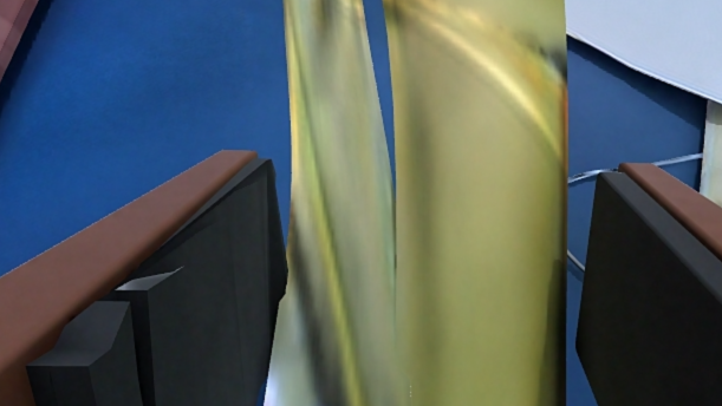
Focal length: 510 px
Say the depth of the spot at column 381, row 228.
A) 45 mm
B) 69 mm
B
Say the depth of the palm leaf located at column 453, row 358.
A) 42 mm
B) 28 mm
C) 62 mm
C
Say the depth of the spot at column 337, row 223.
A) 280 mm
B) 140 mm
C) 70 mm
D) 562 mm
C
Say the depth of the spot at column 707, row 145.
A) 54 mm
B) 399 mm
C) 105 mm
D) 204 mm
D
Say the depth of the spot at column 301, row 308.
A) 66 mm
B) 33 mm
A
Say the depth of the spot at column 459, row 272.
A) 64 mm
B) 42 mm
C) 28 mm
A
Give me the depth of the spot at column 396, row 73.
A) 72 mm
B) 153 mm
A
